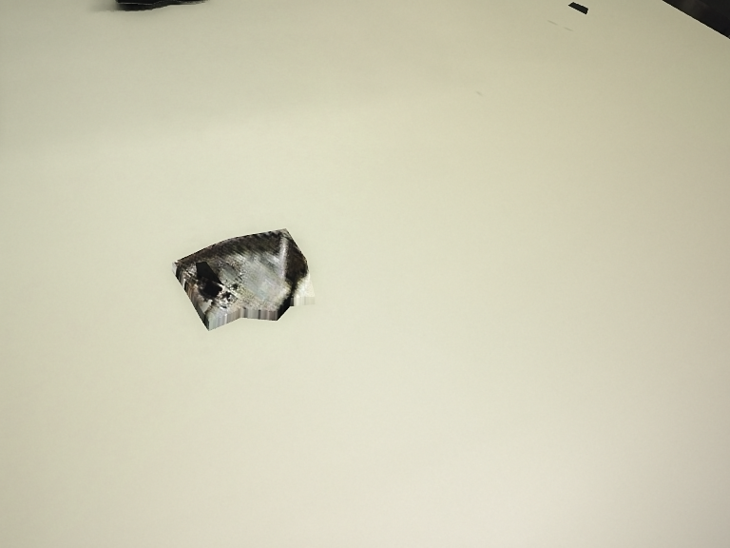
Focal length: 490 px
Of pixel (x=588, y=246) and pixel (x=477, y=516), which is a longer way from the camera? Answer in JSON.
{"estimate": "pixel (x=588, y=246)"}
Given pixel (x=364, y=261) and pixel (x=610, y=456), return the one farther from the camera. Answer in JSON.
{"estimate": "pixel (x=364, y=261)"}
What's the camera's distance to pixel (x=304, y=479)? (Unit: cm) Answer in JSON.
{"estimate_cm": 16.3}
How far from the camera would you say pixel (x=286, y=41) is? (Unit: cm) Answer in JSON.
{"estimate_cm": 35.2}
If I drew a straight line from pixel (x=108, y=354) to pixel (x=304, y=479), how long would it be? (Unit: cm) Answer in JSON.
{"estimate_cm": 8.4}
Is distance camera to pixel (x=108, y=354) smaller than 7 cm? Answer in JSON.
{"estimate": false}
